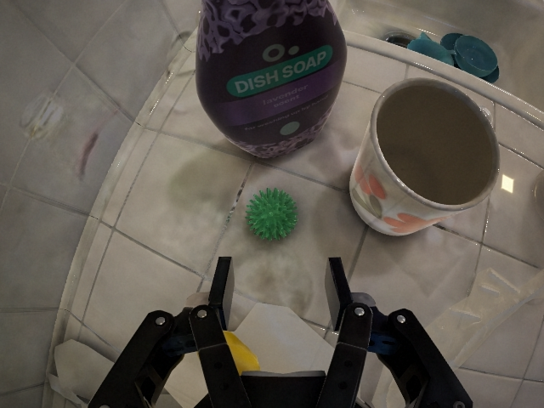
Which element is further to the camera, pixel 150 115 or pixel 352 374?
pixel 150 115

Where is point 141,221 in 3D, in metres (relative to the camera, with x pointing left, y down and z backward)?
(0.125, 0.017, -0.250)

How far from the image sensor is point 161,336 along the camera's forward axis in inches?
3.96

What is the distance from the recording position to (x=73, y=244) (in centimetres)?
23.6

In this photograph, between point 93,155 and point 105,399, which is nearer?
point 105,399

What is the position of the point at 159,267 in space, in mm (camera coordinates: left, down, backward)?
(102, 57, -237)

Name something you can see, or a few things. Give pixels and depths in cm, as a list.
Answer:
- purple soap bottle (291, 58): 13.8 cm
- green spiky ball (280, 207): 20.1 cm

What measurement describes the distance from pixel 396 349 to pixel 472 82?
294mm

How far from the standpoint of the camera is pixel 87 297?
0.238 metres

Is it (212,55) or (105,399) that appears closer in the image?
(105,399)

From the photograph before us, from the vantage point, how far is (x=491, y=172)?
0.408ft

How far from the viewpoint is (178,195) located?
25.1 centimetres

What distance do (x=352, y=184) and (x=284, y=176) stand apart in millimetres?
61

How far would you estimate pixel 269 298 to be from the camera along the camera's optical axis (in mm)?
218

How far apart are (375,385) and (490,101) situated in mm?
312

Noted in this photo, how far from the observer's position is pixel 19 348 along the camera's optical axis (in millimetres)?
175

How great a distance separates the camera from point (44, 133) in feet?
0.554

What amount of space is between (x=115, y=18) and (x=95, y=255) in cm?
23.1
